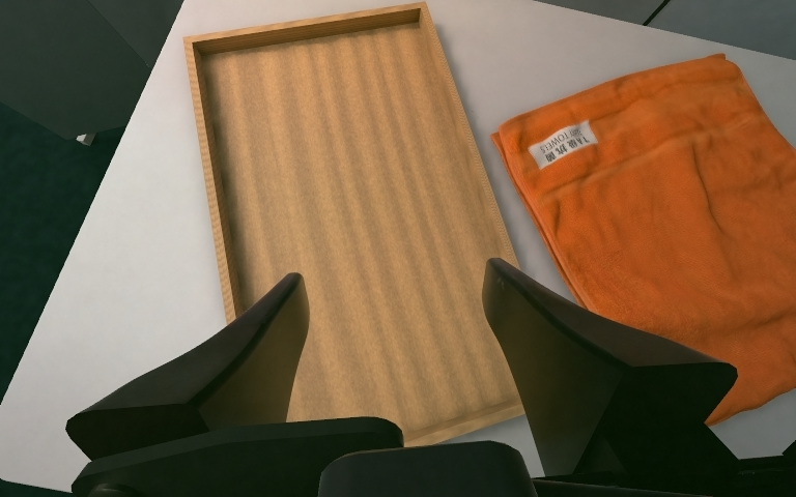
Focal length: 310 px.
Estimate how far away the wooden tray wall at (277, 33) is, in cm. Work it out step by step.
Real span ≈ 24.3 cm
Opposite edges: (194, 46), (419, 12)
Apparent span = √((419 - 194)² + (46 - 12)²) = 228 px
Depth = focal length · real span / apparent span = 310 · 24.3 / 228 = 33.0 cm
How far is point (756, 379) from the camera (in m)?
0.285
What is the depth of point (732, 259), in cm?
32.0
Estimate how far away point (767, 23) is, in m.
0.484
